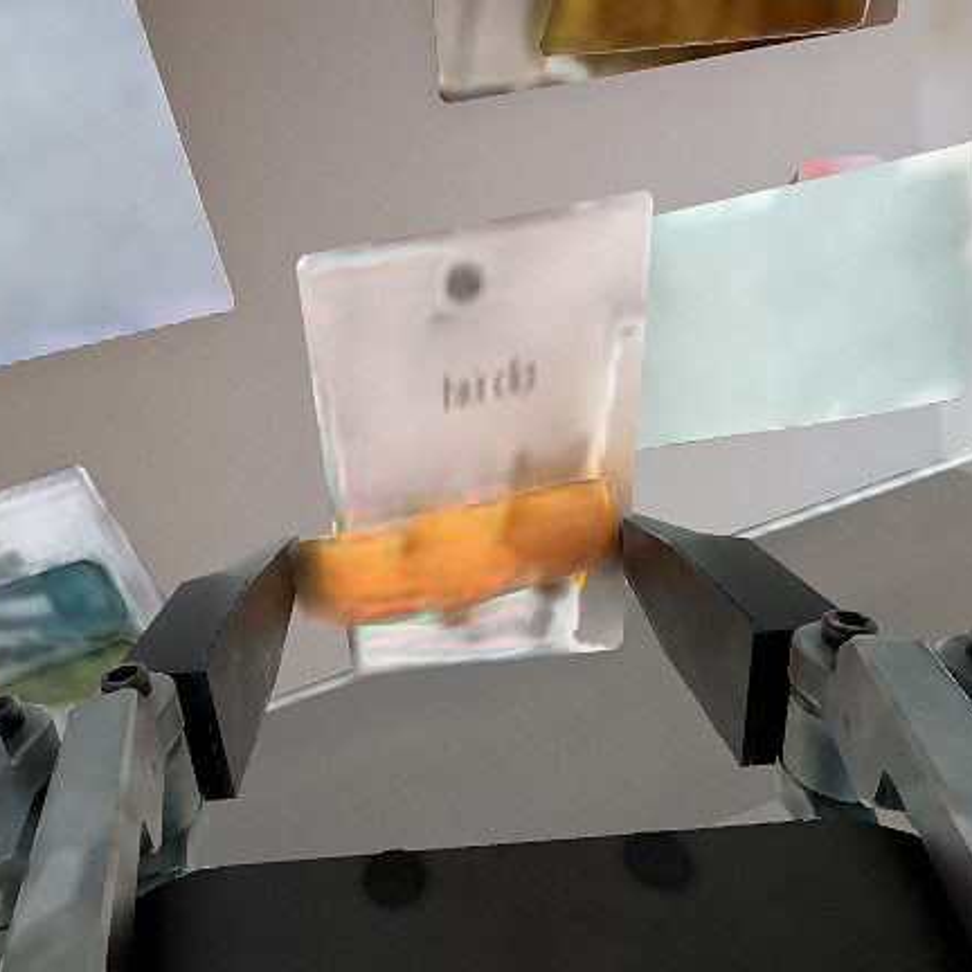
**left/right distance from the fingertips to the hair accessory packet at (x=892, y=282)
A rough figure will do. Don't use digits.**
Eleven centimetres right.

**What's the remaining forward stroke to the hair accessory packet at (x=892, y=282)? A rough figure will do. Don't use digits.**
Three centimetres.

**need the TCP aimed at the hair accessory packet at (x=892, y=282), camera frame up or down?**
Up.

